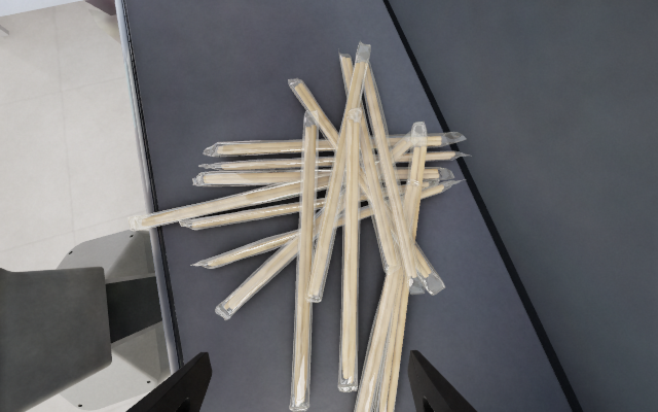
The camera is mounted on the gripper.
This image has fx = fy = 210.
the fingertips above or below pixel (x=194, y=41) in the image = below
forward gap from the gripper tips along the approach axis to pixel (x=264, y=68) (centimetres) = 20.1
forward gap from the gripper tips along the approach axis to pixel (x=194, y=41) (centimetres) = 21.5
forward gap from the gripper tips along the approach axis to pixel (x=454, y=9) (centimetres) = 15.7
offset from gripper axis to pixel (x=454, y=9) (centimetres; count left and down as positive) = -11.9, -20.3
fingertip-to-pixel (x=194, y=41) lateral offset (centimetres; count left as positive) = +14.3
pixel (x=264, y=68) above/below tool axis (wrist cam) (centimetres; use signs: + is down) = -17.1
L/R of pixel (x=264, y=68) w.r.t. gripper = left
